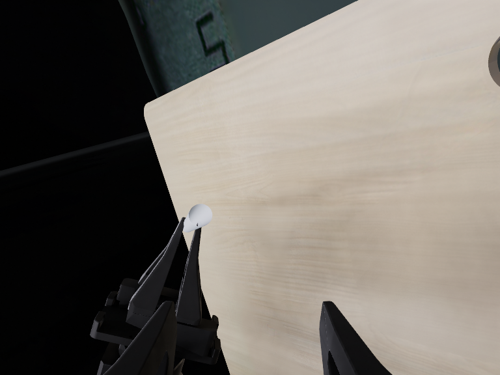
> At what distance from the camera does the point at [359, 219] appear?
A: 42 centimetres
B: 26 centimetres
A
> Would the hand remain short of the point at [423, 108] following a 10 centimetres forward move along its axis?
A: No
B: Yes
B
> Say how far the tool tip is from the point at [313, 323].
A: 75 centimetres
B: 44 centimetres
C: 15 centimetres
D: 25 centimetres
B
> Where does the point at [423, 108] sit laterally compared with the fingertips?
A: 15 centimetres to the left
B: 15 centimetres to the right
B
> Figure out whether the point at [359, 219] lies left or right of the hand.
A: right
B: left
A
